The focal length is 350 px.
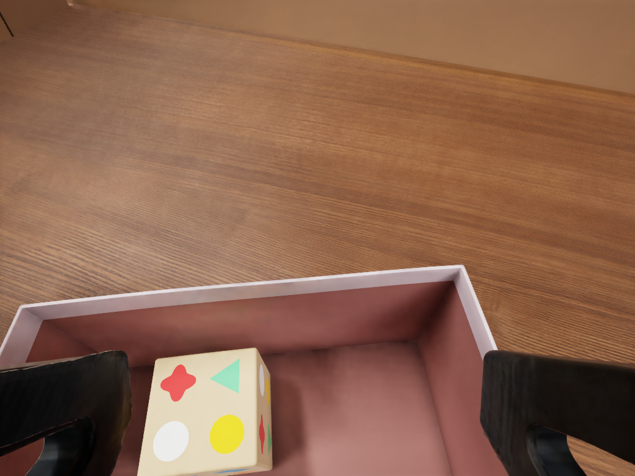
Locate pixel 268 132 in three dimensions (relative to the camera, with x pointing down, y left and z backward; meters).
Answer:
(-0.106, 0.050, -0.351)

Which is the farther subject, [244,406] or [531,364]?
[244,406]

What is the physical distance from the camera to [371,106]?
371 mm

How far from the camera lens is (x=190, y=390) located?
16.1 centimetres

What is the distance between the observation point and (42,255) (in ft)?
0.888

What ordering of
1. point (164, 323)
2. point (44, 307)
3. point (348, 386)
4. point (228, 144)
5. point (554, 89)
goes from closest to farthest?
point (44, 307), point (164, 323), point (348, 386), point (228, 144), point (554, 89)

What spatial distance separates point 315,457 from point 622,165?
350mm

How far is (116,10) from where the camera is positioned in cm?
52.9

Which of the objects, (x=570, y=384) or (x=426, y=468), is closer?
(x=570, y=384)

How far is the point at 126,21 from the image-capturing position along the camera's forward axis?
50.6 cm

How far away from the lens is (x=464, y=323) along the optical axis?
0.151m

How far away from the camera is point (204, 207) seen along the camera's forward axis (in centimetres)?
29.5

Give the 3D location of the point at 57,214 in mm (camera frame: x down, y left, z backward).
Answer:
(-20, 220, -295)

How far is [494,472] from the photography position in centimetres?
13.6

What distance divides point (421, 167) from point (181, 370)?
0.831 feet

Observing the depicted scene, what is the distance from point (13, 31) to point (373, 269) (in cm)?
60.8

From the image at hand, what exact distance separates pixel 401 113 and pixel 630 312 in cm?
25.3
